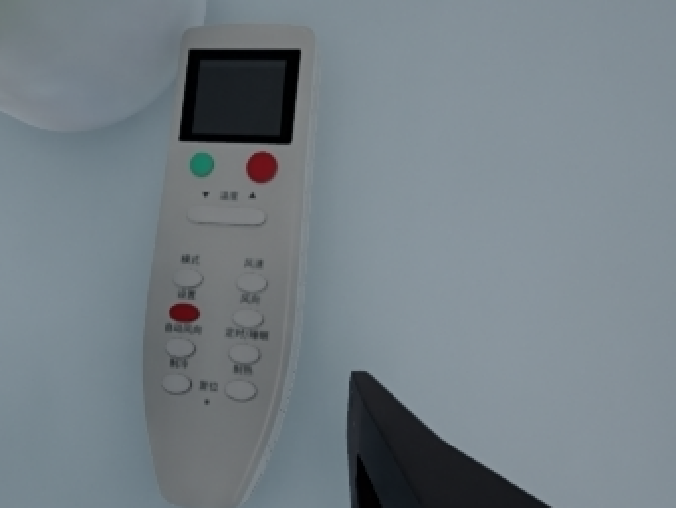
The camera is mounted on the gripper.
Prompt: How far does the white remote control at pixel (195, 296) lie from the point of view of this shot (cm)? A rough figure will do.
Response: Approximately 17 cm.

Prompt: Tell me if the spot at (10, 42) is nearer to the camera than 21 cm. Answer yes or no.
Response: Yes.

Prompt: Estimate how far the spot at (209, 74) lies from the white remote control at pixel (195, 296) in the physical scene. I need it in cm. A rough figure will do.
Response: Approximately 6 cm.

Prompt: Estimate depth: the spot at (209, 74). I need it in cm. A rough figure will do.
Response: Approximately 18 cm.

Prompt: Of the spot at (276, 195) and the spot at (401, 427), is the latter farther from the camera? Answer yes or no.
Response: No.

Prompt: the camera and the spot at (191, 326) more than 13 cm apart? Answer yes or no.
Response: Yes.

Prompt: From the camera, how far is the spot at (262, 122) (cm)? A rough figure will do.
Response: Approximately 17 cm.

